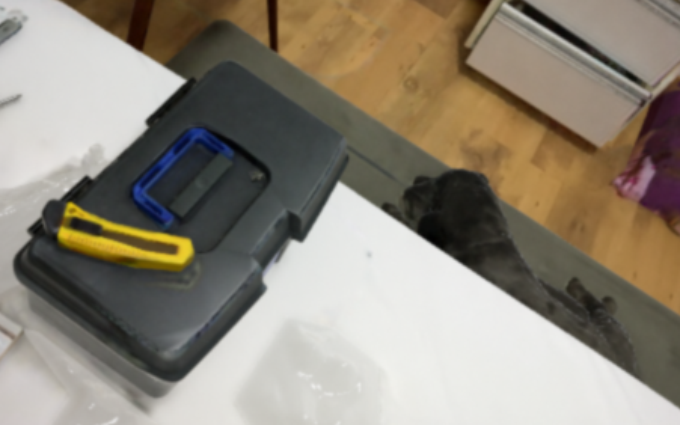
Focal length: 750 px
[INFO] distance camera to the clear bag at (293, 404): 804 millimetres.
[INFO] the yellow utility knife at (128, 246) depth from viewpoint: 710 millimetres.
[INFO] closest between the drawer slide at (6, 32) and the black toolbox at (184, 306): The black toolbox.
[INFO] depth at the surface at (183, 235): 769 millimetres.
[INFO] the surface at (659, 67) camera range: 1839 millimetres.
[INFO] the surface at (661, 121) depth: 2135 millimetres.
